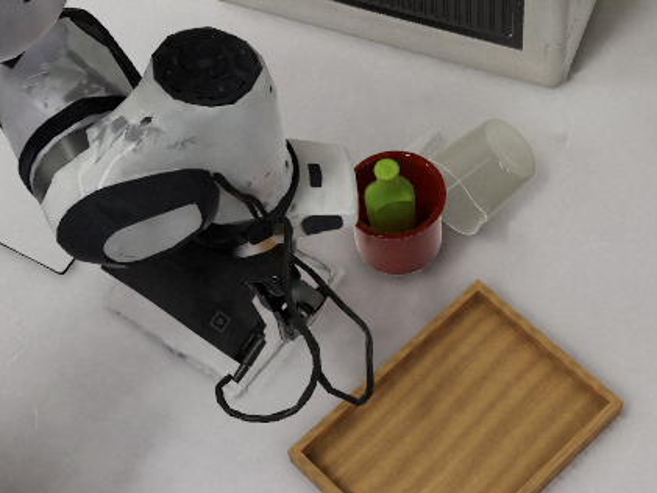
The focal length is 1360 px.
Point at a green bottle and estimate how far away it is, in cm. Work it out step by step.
Location: (383, 200)
Edges: (365, 196), (414, 196)
Size in the image = 414 − 365 = 49 px
Real size ≈ 4.3 cm
Depth = focal length × real size / size in the image = 1360 × 4.3 / 49 = 119.3 cm
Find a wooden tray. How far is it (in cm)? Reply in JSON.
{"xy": [322, 485], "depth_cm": 112.6}
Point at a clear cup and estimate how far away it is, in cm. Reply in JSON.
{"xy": [498, 163], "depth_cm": 120.8}
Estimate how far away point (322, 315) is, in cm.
122.8
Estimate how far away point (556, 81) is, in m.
1.31
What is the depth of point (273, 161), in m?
0.93
